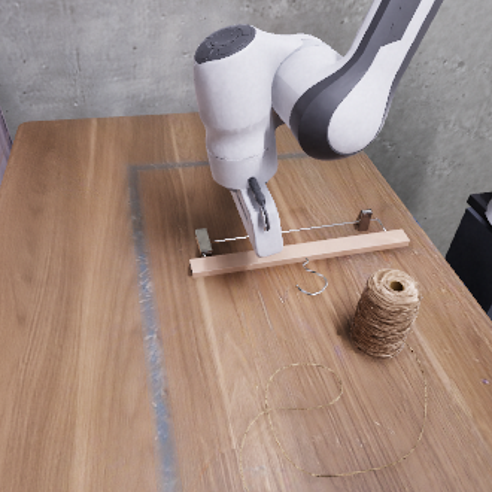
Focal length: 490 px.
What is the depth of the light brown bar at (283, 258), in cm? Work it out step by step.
True span ≈ 35.3 cm
Edges: (190, 269), (408, 244)
Apparent span = √((408 − 190)² + (269 − 244)²) = 219 px
Distance = focal length × true span ÷ apparent span = 490 × 35.3 ÷ 219 = 79.0 cm
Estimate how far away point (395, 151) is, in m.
1.338
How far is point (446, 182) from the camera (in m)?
1.441
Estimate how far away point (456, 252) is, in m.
0.941
